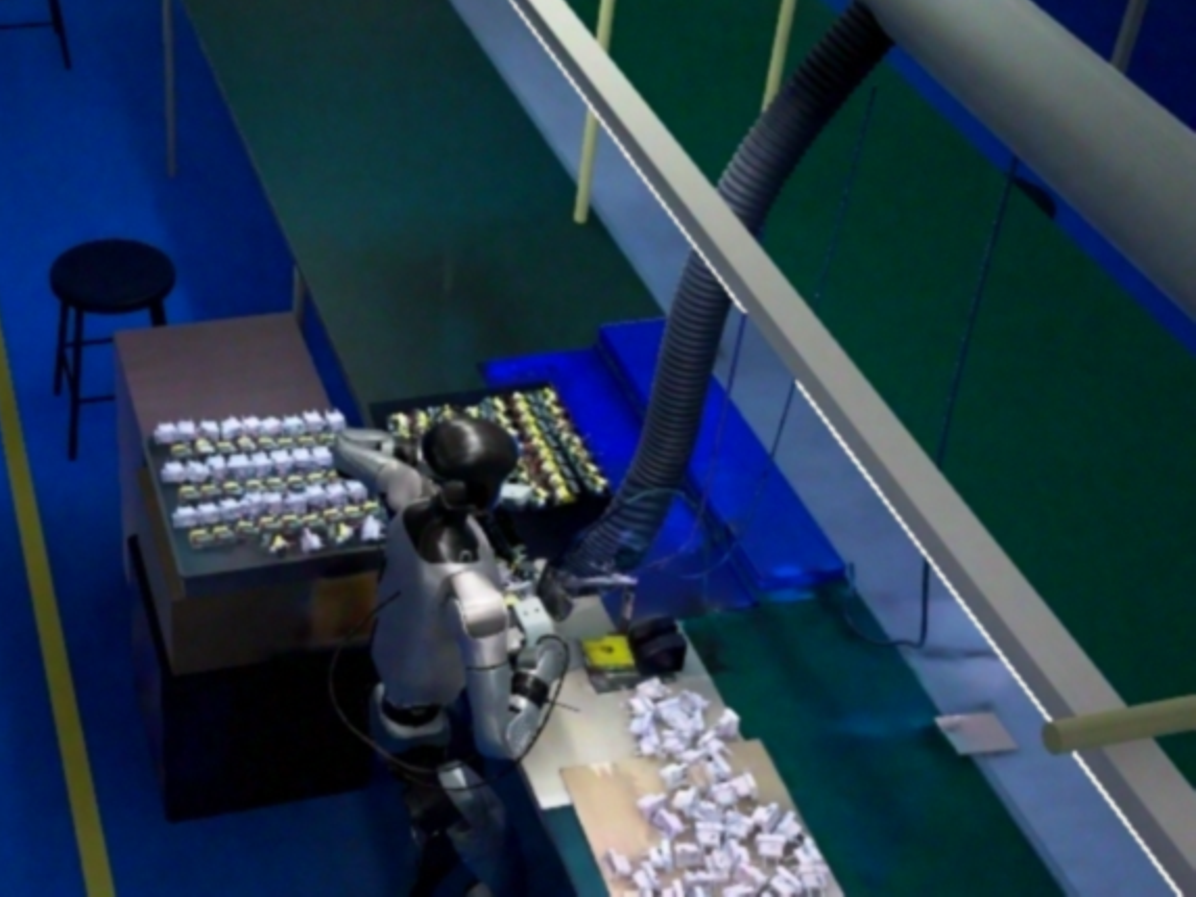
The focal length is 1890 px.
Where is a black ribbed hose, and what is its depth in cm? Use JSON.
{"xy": [760, 151], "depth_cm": 267.5}
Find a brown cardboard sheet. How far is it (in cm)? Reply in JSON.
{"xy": [610, 787], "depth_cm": 290.1}
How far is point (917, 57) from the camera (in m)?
2.488
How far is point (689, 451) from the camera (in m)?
2.979
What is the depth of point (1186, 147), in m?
2.087
